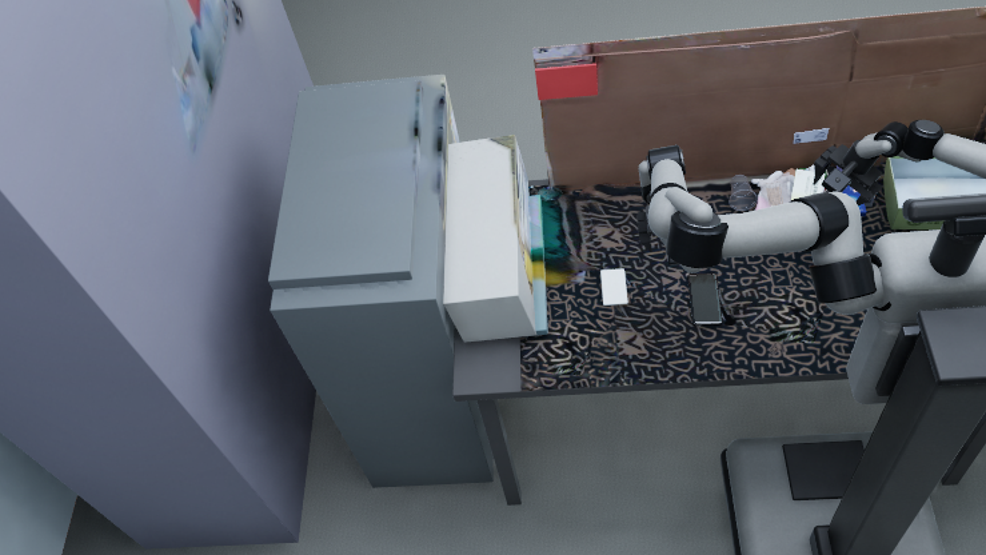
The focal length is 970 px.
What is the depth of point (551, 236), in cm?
230.7
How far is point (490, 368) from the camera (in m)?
2.124
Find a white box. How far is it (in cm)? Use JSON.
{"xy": [490, 252], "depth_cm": 209.1}
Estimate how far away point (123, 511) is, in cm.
251.5
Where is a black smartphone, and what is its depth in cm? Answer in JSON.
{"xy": [710, 298], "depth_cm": 214.5}
